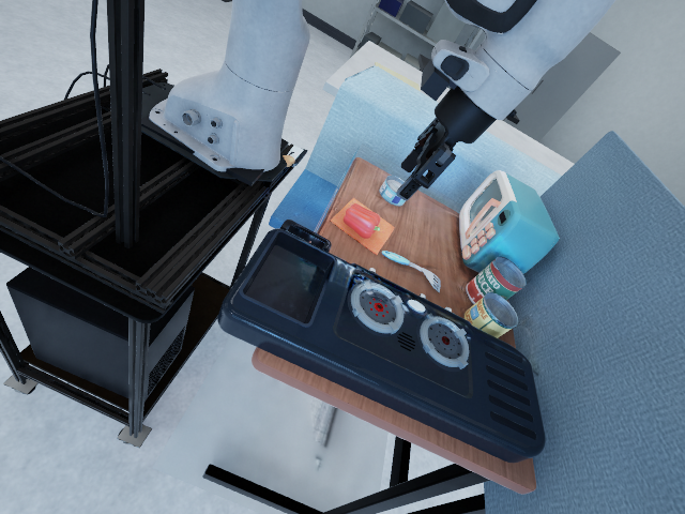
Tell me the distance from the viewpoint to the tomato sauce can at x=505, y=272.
64.2 cm
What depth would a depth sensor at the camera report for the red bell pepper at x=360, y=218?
62.7 cm
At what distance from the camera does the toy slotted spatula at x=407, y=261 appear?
64.1 cm
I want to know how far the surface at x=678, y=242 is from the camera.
46.1 cm
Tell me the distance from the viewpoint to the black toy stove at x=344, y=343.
43.5 cm
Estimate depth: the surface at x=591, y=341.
51.1 cm
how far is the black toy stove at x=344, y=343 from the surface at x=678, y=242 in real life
45.8 cm
